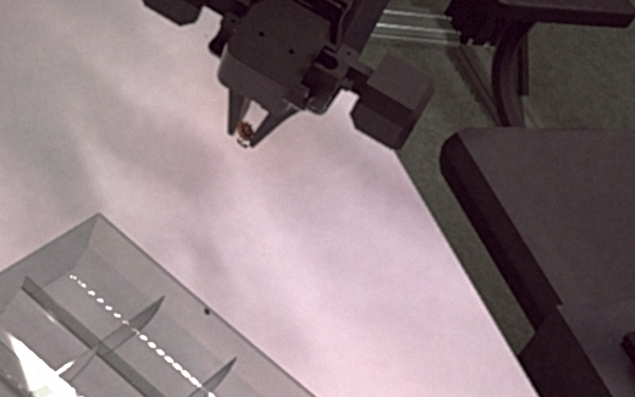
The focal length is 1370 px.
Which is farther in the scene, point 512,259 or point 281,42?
point 512,259

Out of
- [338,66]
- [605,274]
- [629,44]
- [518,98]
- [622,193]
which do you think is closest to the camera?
[338,66]

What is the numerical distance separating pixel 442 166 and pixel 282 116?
0.647 meters

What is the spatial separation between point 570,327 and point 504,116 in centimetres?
65.6

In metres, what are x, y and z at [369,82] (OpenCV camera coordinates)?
(0.032, -0.071, 0.835)

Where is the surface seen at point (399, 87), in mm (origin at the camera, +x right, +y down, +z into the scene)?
(51, -68, 844)

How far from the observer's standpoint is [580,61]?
102.60 inches

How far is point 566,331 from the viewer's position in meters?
1.017

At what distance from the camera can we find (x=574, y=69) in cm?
257.7

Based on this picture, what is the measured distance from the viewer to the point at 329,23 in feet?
2.647

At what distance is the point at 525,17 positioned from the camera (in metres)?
1.485

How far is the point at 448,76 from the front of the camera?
93.81 inches

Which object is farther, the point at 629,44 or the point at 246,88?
the point at 629,44

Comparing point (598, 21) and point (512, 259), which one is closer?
point (512, 259)

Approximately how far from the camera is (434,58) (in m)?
2.406

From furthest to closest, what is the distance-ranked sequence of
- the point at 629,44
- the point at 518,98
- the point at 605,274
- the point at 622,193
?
the point at 629,44 > the point at 518,98 > the point at 622,193 > the point at 605,274

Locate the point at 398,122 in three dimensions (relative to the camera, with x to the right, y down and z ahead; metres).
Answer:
(0.049, -0.046, 0.831)

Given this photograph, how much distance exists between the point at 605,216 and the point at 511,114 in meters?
0.217

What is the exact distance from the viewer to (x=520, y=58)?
7.538ft

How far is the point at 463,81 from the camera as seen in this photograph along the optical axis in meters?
2.391

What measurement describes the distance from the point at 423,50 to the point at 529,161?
3.099 feet

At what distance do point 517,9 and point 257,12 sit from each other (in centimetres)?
72.2

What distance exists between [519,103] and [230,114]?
4.793ft
